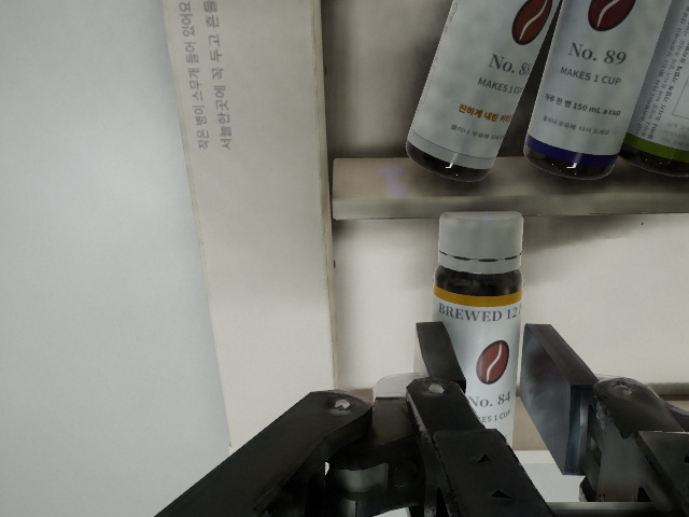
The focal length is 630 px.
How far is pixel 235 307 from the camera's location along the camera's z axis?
0.576ft

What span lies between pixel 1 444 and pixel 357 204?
0.172 m

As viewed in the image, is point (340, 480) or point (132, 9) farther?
point (132, 9)

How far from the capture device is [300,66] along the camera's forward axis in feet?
0.472

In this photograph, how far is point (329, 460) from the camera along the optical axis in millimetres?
114

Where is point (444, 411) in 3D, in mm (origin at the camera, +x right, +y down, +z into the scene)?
(18, 27, 112)

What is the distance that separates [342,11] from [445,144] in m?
0.045

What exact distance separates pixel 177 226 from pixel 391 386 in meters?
0.093

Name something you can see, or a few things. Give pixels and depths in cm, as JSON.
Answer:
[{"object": "white bottle", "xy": [589, 96], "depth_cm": 14.8}]

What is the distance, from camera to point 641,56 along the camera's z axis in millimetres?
145

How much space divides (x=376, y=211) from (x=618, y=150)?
0.063 metres

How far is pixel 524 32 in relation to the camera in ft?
0.466

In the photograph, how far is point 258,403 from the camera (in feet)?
0.627

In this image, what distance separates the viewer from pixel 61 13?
165 mm

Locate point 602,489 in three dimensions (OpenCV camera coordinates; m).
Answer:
(0.047, 0.042, 0.114)

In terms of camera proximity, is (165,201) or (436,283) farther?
(165,201)

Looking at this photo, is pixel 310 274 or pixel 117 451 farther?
pixel 117 451

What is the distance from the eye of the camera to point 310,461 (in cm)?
10.0
